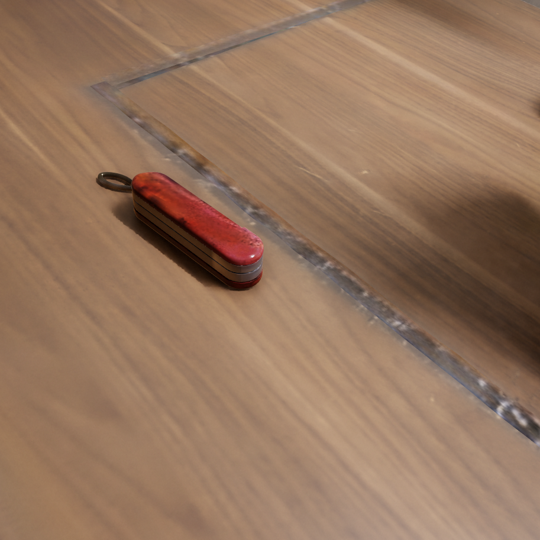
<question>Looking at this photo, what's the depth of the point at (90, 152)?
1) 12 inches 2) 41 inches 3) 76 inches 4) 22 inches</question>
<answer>4) 22 inches</answer>
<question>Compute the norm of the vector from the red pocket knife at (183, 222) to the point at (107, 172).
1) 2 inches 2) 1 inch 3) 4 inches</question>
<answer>3) 4 inches</answer>
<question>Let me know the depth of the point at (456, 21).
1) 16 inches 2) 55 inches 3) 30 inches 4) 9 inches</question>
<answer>3) 30 inches</answer>
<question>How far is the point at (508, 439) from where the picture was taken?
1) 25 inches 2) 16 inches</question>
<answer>2) 16 inches</answer>
